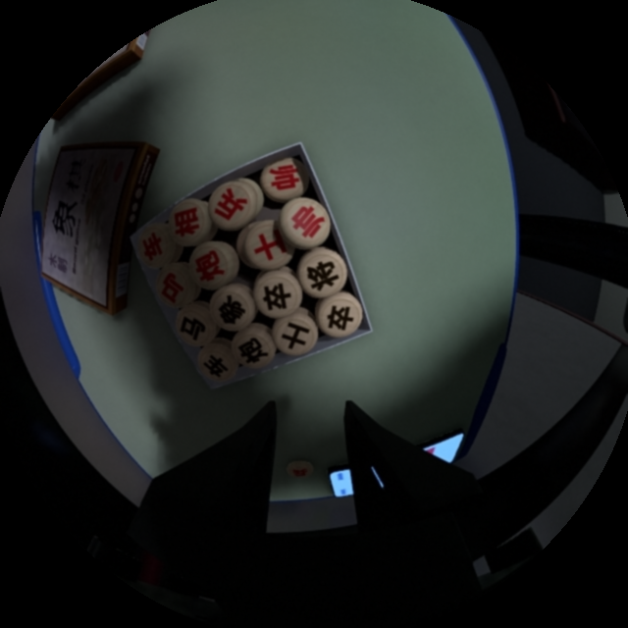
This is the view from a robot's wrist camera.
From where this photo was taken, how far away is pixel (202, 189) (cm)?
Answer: 10
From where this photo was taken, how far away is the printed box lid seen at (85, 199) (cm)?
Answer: 8
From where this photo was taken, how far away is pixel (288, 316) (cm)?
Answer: 12
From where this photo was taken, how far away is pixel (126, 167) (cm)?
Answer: 8
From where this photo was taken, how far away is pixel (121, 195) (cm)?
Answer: 9
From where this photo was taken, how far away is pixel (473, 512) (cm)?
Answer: 16
